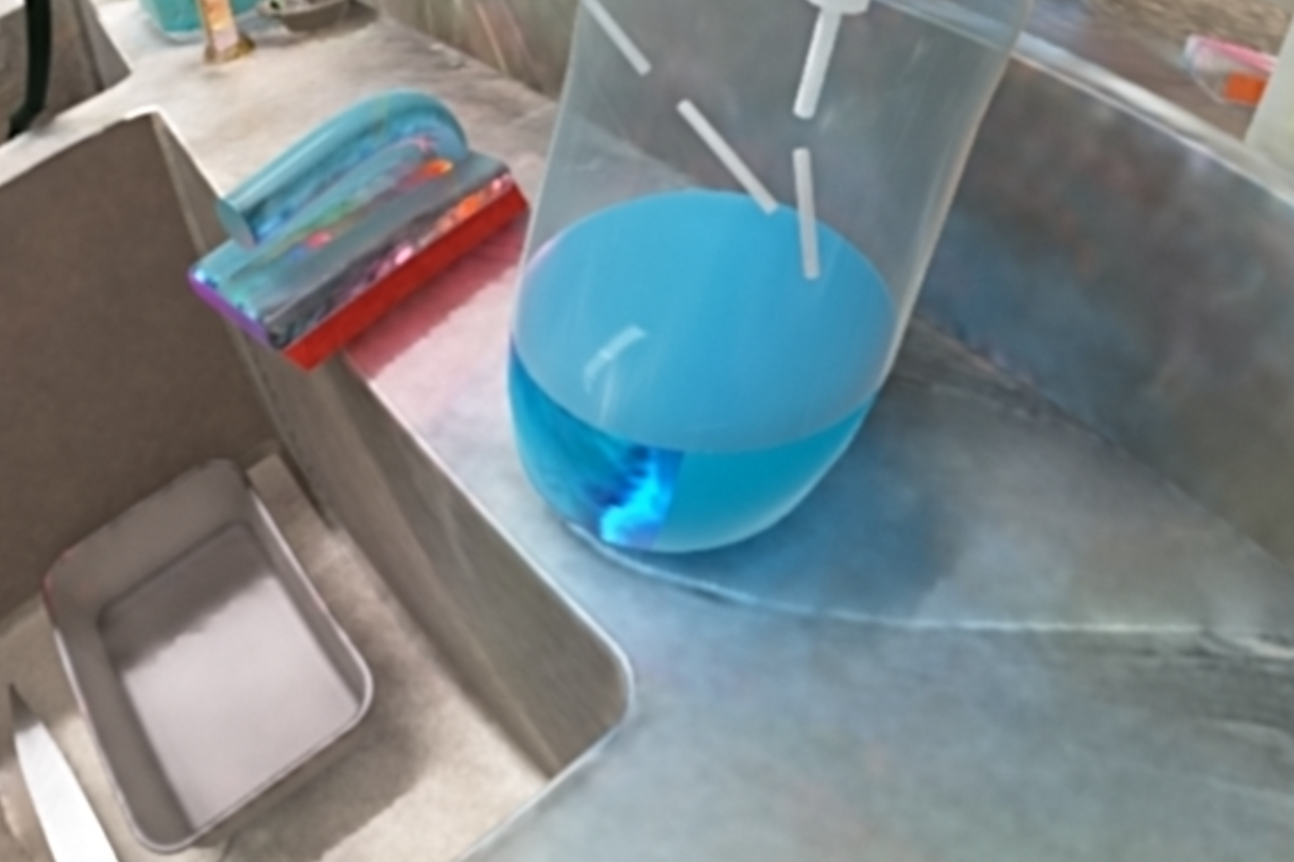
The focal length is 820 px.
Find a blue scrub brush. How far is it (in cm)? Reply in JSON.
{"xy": [286, 283], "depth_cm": 22.8}
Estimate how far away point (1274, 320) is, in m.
0.190
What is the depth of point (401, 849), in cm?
39.6
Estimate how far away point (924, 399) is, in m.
0.258
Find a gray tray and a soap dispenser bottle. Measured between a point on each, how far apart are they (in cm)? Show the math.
Gray tray: at (234, 691), depth ≈ 44.1 cm
Soap dispenser bottle: at (853, 35), depth ≈ 10.9 cm
Difference across the image ≈ 42.4 cm
Depth difference = 44.1 - 10.9 = 33.2 cm
Distance = √(difference across the image² + depth difference²) = √(42.4² + 33.2²) = 53.9 cm
